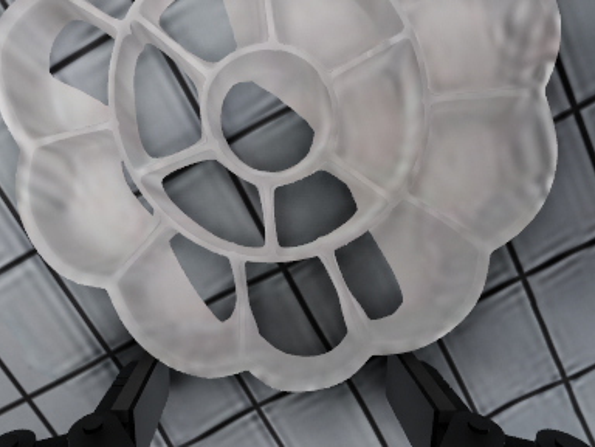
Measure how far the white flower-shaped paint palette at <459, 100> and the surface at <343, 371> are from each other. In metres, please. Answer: Around 0.099 metres.
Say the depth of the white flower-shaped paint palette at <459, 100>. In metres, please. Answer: Around 0.117 metres.
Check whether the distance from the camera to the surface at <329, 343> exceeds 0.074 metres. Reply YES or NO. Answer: YES.
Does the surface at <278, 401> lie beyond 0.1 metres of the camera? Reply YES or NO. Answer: YES.
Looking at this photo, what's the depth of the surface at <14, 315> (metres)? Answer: Around 0.124 metres.
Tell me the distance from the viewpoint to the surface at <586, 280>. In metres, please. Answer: Around 0.147 metres.
